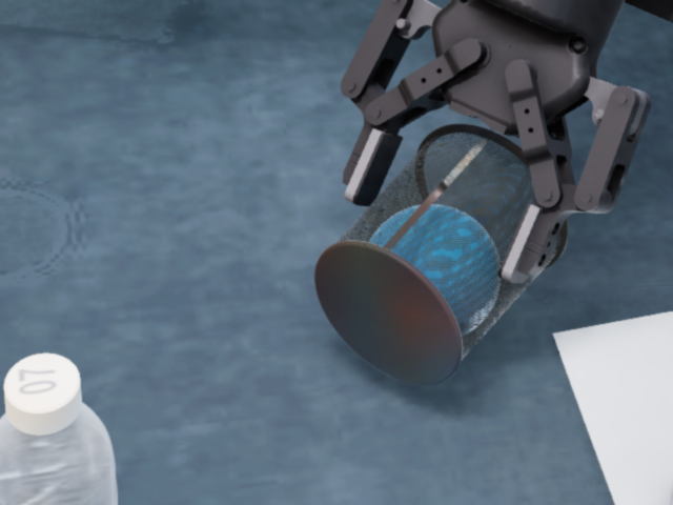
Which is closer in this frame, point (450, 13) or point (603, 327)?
point (450, 13)

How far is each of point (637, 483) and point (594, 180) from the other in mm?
150

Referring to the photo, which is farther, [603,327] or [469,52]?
[603,327]

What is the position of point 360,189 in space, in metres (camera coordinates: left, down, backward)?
(-0.011, -0.030, -1.002)

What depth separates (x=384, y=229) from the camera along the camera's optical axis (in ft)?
3.281

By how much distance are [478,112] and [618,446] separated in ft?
0.575

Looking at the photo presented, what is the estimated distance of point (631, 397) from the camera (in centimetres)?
102.1

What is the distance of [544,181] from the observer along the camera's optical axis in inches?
37.73

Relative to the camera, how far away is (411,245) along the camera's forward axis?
984mm

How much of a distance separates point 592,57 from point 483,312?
134 mm

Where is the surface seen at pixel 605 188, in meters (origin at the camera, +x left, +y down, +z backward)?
(-0.122, -0.029, -0.948)

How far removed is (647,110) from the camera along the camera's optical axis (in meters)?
0.959

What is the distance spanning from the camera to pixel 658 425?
1.010m

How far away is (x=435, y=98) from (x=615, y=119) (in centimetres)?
9.7

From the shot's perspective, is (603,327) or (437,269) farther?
(603,327)

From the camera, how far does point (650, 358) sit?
103.7 cm

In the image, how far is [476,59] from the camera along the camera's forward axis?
3.172 feet
